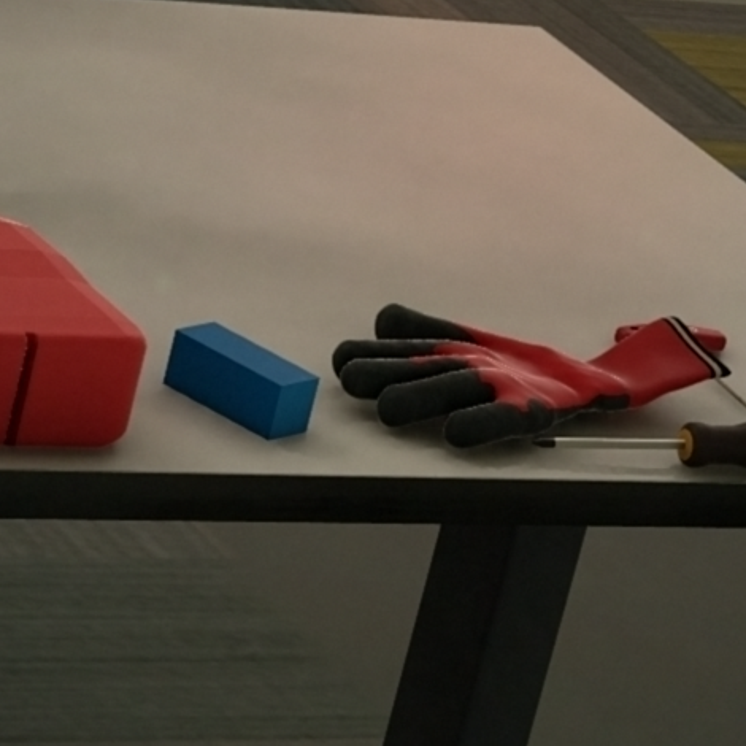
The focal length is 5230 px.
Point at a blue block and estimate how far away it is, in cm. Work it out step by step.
Location: (243, 381)
Opposite edges: (171, 344), (309, 417)
Apparent span = sqrt((309 - 171)**2 + (417 - 344)**2) = 156 px
Physical span ~ 9.2 cm
Depth = focal length * physical span / apparent span = 5230 * 9.2 / 156 = 308.4 cm
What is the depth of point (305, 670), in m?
4.578
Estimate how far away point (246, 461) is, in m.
2.958
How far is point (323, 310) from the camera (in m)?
3.220
